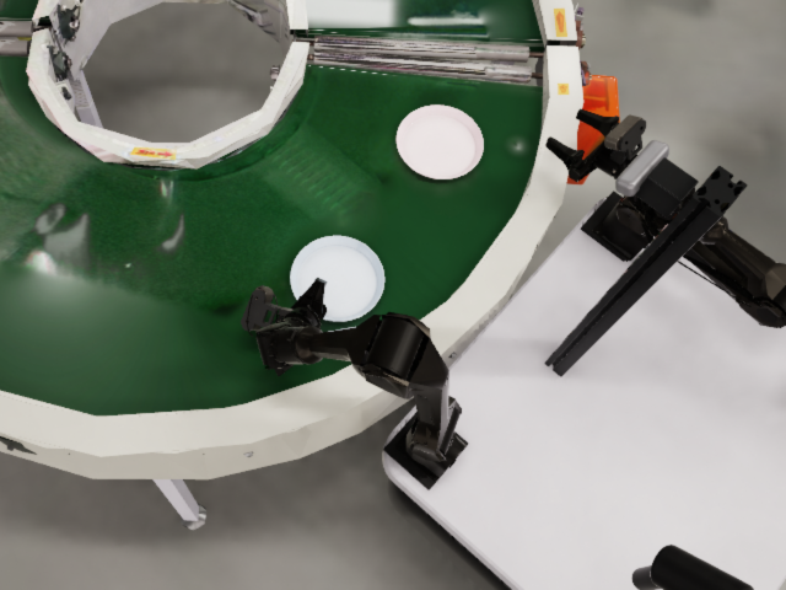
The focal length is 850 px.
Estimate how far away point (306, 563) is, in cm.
220.1
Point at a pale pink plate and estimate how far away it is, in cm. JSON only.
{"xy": [434, 128], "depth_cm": 177.0}
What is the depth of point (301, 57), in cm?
179.5
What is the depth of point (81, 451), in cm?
145.2
